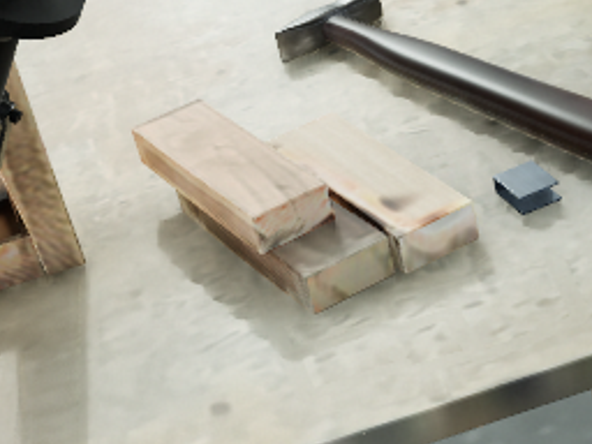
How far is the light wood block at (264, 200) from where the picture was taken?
Roughly 89.7 cm
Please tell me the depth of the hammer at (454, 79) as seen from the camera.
Roughly 102.9 cm
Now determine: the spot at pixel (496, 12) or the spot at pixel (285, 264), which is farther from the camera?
The spot at pixel (496, 12)
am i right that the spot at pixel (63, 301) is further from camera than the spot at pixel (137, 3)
No
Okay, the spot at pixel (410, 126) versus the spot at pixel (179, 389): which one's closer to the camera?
The spot at pixel (179, 389)
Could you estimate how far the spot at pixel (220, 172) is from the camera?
Roughly 93.5 cm
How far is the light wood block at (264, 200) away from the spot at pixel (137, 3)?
Roughly 45.1 cm
